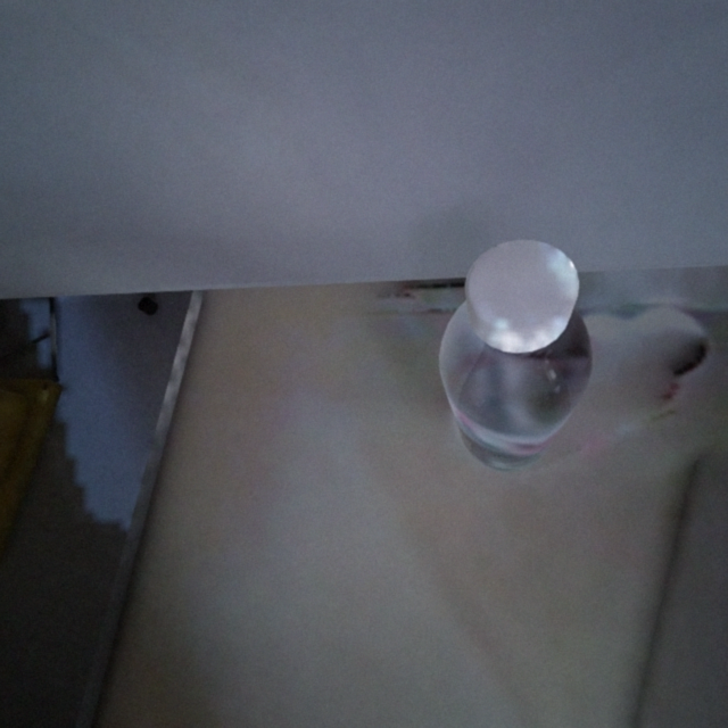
Let me know the depth of point column 89, row 721.
(A) 31.8 cm
(B) 22.4 cm
(A)
Please tell me the depth of point column 720, row 590 as seen from the camera.
(A) 20.2 cm
(B) 40.0 cm
(A)
Check the photo: how much farther is point column 59, row 480 than point column 365, row 66?
(A) 26.6 cm
(B) 12.9 cm
(A)
If I'm looking through this camera, how far away is point column 21, row 509?
(A) 22.3 cm
(B) 38.9 cm
(C) 12.8 cm
(D) 67.6 cm
(B)
the camera and point column 74, row 698 more than 20 cm apart?
(A) Yes
(B) No
(A)
What depth would a depth sensor at the camera report for point column 80, row 605?
(A) 87.1 cm
(B) 33.9 cm
(C) 54.4 cm
(B)
What's the distance between point column 365, row 66 and point column 59, row 480?
(A) 42.7 cm
(B) 87.0 cm
(A)
